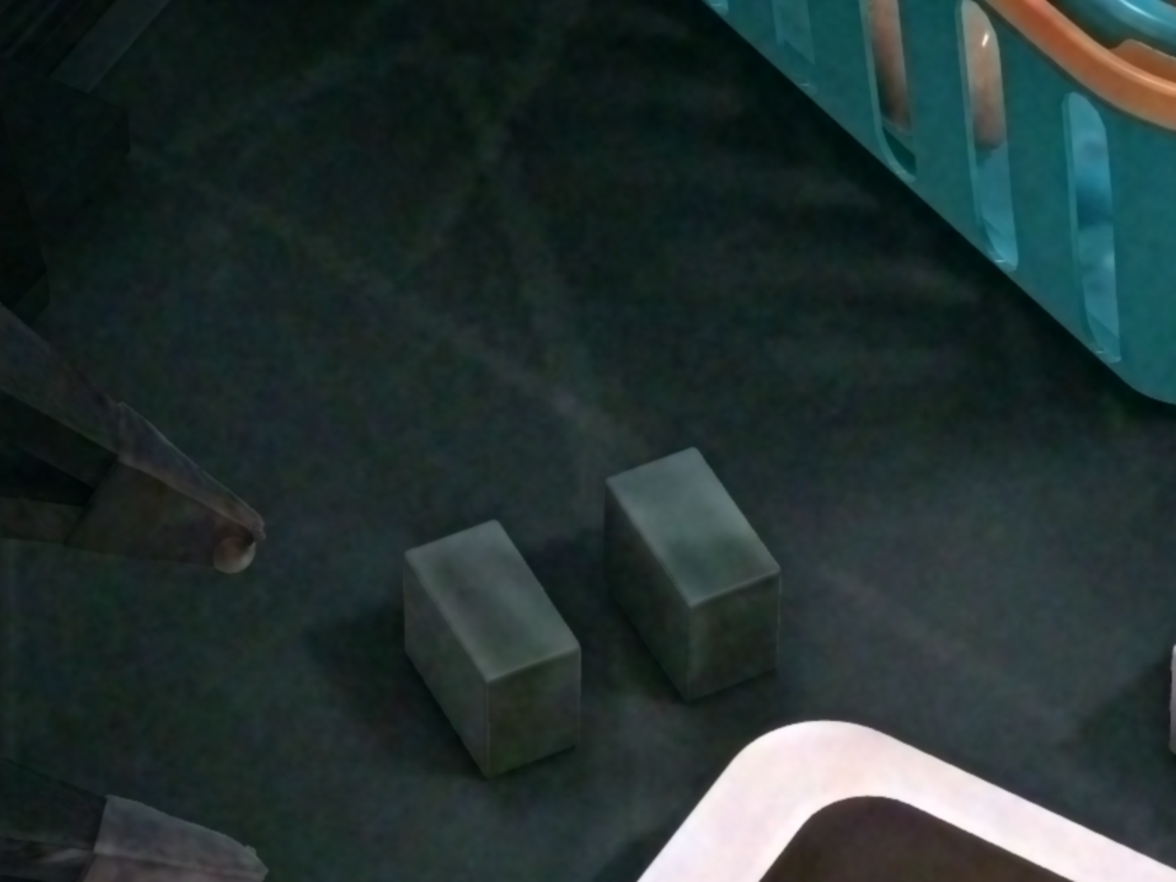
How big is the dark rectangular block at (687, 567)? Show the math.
True size ≈ 4.7 cm
Edges: (623, 471), (759, 674)
Size in the image = √((759 − 623)² + (674 − 471)²) = 244 px
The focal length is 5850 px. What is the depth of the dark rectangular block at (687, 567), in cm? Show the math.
Distance = focal length × true size / size in the image = 5850 × 4.7 / 244 = 112.7 cm
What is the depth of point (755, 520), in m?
1.157
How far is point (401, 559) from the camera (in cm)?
114.6
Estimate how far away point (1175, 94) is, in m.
1.060
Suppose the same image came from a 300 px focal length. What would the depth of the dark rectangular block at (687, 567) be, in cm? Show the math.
Distance = focal length × true size / size in the image = 300 × 4.7 / 244 = 5.8 cm
